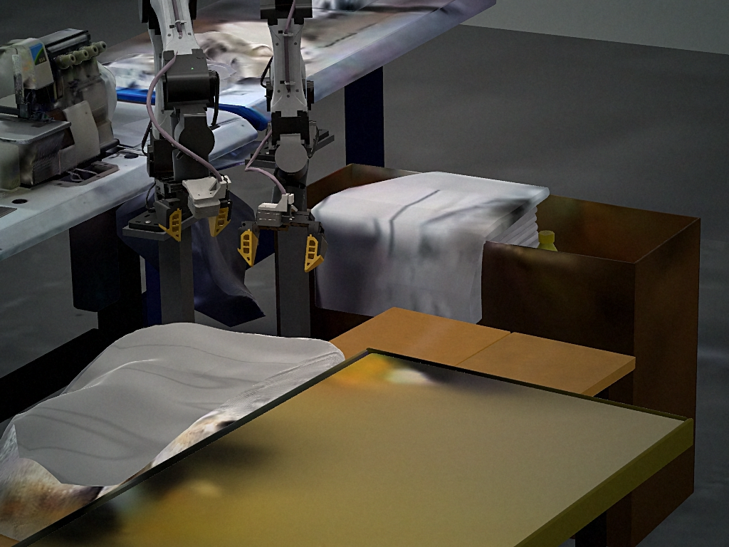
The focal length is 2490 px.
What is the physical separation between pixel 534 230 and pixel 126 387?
4.168 feet

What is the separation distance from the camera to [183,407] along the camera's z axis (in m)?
3.89

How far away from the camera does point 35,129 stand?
4.47 meters

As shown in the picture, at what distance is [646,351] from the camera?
471.6 centimetres

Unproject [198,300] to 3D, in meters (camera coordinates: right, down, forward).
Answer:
(-0.318, 0.052, 4.767)

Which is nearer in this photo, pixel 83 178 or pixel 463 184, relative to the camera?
pixel 83 178

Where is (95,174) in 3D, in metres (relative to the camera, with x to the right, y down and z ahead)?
(-0.495, -0.183, 4.584)

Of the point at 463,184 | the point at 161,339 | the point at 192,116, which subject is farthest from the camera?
the point at 463,184

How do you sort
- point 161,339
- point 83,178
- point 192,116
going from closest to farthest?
point 192,116
point 161,339
point 83,178

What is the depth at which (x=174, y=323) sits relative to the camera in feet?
13.88

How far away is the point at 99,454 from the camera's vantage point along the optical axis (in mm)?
3859

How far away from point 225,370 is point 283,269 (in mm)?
687

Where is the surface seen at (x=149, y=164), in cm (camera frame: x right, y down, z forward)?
(-36.4, -18.5, 420.4)

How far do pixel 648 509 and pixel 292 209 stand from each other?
1.03 meters

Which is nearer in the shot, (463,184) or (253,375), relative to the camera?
(253,375)

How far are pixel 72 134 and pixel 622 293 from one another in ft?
3.48

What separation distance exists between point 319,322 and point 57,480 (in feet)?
4.15

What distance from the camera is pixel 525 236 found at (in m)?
4.96

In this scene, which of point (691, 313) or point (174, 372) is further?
point (691, 313)

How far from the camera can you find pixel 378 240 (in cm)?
484.4

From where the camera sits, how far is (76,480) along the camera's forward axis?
3.83 metres

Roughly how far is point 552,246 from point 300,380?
3.522 ft

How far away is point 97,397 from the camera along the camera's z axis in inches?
156.22
